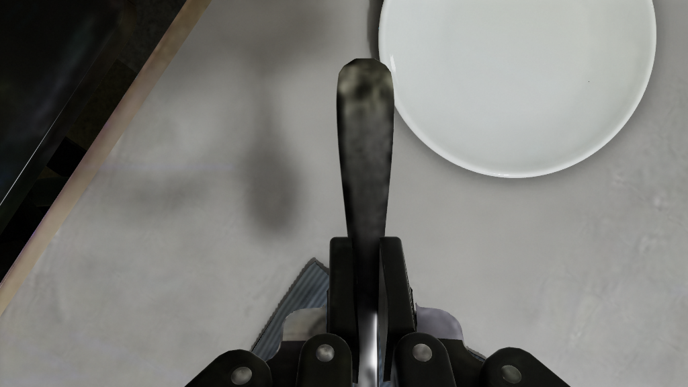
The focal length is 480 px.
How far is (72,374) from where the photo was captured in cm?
26.8

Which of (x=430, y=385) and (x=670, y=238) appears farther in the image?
(x=670, y=238)

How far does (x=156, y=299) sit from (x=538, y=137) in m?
0.223

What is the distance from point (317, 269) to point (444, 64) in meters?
0.127

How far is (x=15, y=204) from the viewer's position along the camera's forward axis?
29.6cm

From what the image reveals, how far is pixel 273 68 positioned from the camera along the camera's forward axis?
257 millimetres

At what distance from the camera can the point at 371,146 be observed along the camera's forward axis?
5.53 inches

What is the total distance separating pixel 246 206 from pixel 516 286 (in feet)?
0.504

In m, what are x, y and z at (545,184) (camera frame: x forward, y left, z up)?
(0.260, -0.109, 0.005)

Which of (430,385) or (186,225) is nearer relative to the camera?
(430,385)

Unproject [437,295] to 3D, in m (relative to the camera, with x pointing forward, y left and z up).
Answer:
(0.264, -0.051, -0.056)

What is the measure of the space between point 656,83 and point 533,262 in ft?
0.377

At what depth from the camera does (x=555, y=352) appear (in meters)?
0.265

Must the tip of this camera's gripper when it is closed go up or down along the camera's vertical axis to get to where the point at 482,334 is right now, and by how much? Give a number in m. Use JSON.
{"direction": "down", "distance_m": 0.057}

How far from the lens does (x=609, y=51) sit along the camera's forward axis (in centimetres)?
24.8

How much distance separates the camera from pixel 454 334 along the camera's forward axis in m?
0.119

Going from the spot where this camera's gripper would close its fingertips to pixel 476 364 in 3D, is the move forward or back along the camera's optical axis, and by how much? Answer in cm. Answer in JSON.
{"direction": "back", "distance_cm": 4.0}

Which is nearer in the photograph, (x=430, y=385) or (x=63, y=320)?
(x=430, y=385)

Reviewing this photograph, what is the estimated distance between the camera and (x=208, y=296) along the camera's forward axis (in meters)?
0.265

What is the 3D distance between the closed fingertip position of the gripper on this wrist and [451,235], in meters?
0.122

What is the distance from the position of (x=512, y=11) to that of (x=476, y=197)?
0.323ft

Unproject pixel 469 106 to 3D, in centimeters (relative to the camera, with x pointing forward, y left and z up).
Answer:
(25.2, -6.5, 4.5)

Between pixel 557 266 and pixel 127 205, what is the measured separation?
9.29 inches

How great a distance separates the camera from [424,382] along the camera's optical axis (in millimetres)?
101

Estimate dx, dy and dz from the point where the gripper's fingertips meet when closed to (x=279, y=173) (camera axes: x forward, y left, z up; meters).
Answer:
(0.109, 0.042, 0.031)
